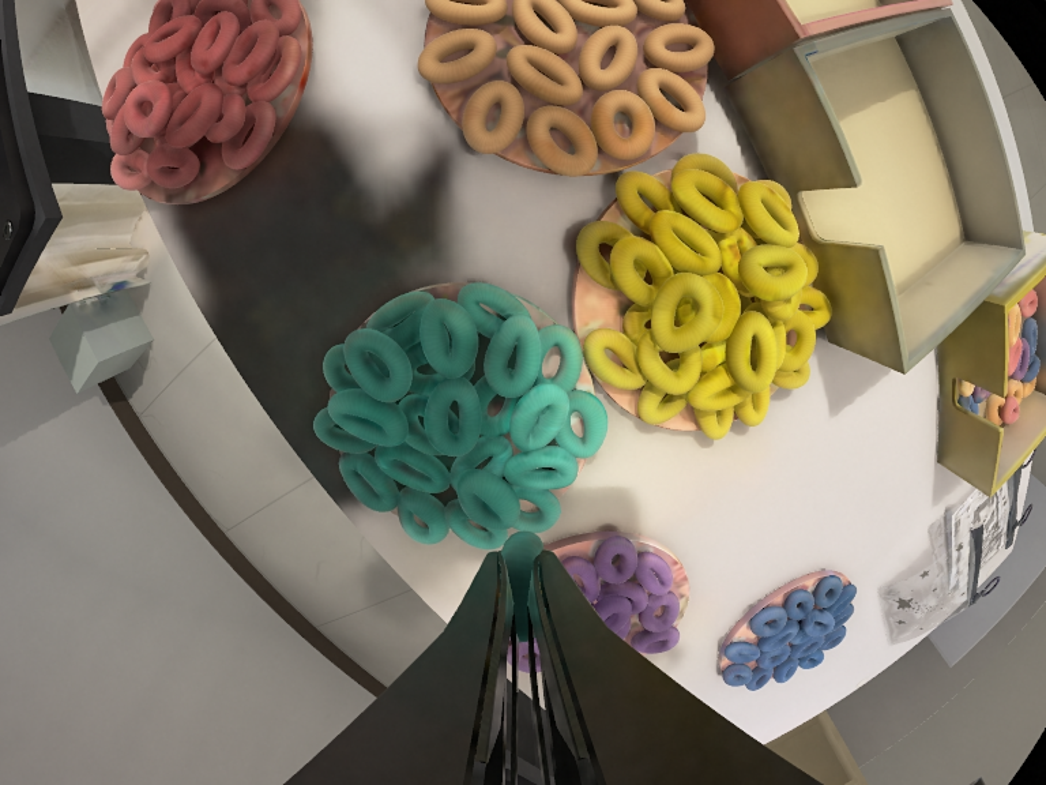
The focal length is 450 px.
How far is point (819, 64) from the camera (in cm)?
11.9
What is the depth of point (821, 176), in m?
0.114
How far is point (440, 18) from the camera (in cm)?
11.4
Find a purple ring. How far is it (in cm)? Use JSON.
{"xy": [651, 645], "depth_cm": 20.4}
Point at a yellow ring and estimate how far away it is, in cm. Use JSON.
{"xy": [783, 290], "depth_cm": 12.3}
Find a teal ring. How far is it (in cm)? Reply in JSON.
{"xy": [455, 364], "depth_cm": 14.0}
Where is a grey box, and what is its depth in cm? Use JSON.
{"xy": [911, 244], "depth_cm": 14.4}
